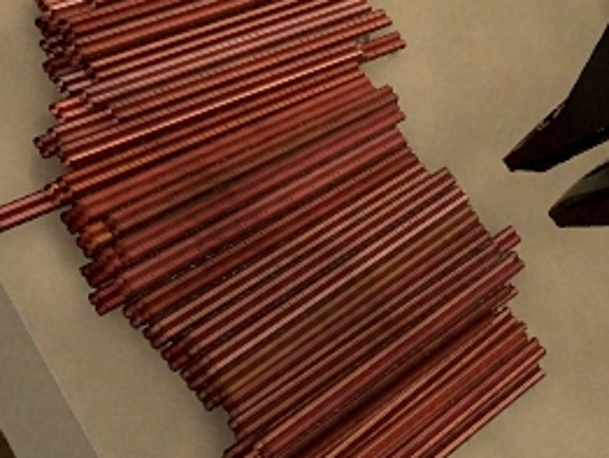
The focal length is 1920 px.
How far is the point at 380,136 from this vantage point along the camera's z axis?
0.532 metres

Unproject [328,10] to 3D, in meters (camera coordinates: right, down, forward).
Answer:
(0.007, -0.062, 0.548)

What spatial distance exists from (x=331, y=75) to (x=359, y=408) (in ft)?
0.345

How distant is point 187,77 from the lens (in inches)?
19.28

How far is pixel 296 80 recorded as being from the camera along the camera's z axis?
521 mm

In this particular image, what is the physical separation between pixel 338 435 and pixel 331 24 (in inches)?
5.33

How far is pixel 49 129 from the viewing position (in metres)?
0.453

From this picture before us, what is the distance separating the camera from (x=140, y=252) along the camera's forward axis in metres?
0.441

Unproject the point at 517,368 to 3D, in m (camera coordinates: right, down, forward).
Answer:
(0.057, 0.037, 0.523)

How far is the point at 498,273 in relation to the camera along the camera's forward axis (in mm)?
531

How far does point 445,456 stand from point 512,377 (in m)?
0.041

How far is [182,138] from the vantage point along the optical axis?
18.77 inches

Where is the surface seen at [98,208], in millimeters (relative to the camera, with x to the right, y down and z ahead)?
(-48, -5, 443)

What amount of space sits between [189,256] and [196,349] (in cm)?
2.6

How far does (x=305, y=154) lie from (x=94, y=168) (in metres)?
0.072

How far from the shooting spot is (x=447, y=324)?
504mm

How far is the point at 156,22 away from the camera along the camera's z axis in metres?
0.489

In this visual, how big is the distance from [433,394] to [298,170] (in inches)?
2.61
